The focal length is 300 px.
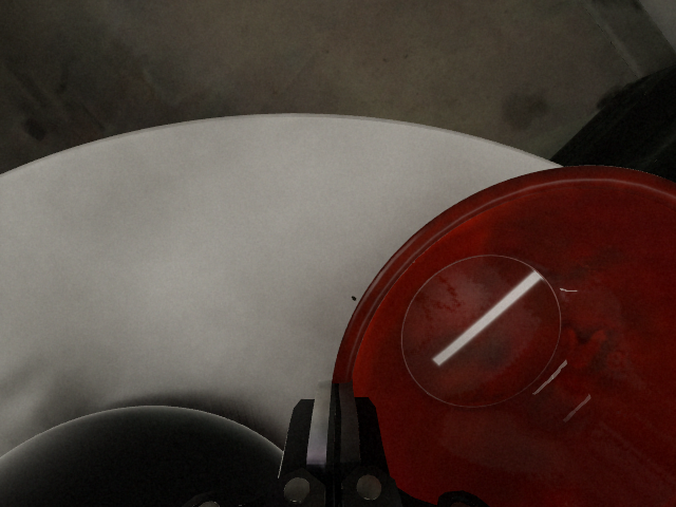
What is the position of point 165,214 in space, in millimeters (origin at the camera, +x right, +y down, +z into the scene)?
(-103, -23, 182)

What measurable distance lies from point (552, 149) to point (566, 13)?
1.218 feet

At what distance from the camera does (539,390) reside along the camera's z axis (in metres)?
0.165

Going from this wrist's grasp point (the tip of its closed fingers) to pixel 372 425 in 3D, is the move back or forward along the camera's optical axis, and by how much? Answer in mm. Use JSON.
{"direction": "back", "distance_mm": 21}

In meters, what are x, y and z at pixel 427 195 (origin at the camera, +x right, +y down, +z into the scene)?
(0.055, -0.035, 0.187)

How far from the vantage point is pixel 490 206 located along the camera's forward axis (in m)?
0.094

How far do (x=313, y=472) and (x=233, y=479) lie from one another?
10.3cm

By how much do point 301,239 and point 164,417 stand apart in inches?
4.89

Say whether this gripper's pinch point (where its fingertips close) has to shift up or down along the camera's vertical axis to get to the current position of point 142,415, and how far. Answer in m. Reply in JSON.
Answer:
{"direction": "down", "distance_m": 0.036}

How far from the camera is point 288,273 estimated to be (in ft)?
0.623

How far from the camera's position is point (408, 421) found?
0.153 m

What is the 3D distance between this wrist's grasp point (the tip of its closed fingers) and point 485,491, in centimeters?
9.9

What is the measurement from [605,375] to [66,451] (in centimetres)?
26.1

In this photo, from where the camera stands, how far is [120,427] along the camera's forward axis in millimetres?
156

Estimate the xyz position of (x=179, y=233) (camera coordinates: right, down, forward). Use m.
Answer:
(-0.096, -0.012, 0.184)

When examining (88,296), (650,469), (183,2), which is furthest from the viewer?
(183,2)

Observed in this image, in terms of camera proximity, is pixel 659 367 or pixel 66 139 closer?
pixel 659 367

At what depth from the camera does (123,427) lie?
0.156 meters

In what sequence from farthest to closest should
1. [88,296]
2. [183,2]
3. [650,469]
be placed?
1. [183,2]
2. [88,296]
3. [650,469]

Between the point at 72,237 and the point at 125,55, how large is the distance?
36.66 inches

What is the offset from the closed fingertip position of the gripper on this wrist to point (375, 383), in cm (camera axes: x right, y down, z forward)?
(1.8, 0.9, 3.3)

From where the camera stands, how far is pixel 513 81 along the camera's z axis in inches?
34.56

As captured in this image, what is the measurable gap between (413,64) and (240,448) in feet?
3.220

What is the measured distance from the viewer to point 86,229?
18.1 centimetres

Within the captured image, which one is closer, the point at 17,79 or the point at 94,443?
the point at 94,443

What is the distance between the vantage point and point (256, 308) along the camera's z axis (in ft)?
0.631

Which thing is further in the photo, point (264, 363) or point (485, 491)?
point (264, 363)
